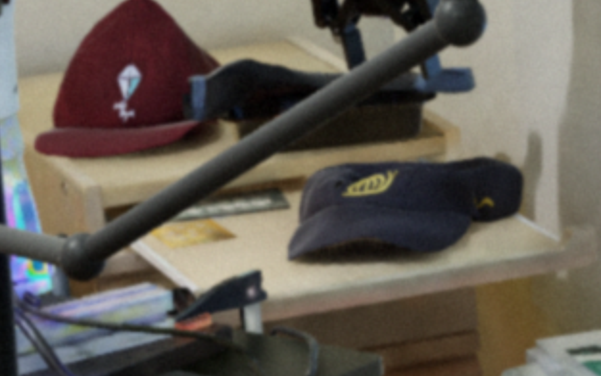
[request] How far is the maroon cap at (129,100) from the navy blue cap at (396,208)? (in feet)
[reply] 1.5 ft
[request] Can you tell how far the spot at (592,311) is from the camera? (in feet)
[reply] 13.4 ft
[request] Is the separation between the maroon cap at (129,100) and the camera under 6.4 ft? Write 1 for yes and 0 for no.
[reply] 0
